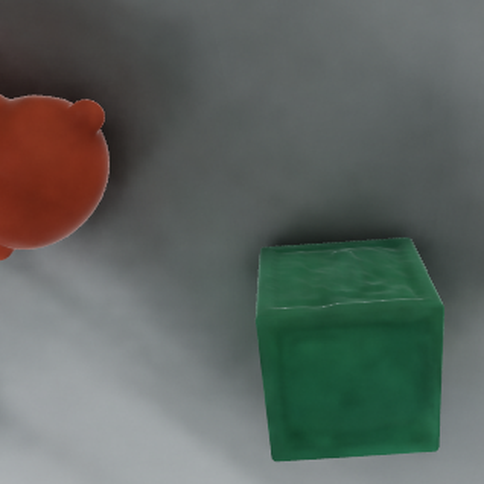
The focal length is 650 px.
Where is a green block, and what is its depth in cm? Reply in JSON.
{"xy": [350, 355], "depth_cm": 19.1}
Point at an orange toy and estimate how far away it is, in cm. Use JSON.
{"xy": [19, 184], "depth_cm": 18.4}
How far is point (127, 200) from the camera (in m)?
0.225
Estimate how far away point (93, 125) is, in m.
0.189
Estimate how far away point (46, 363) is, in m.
0.255
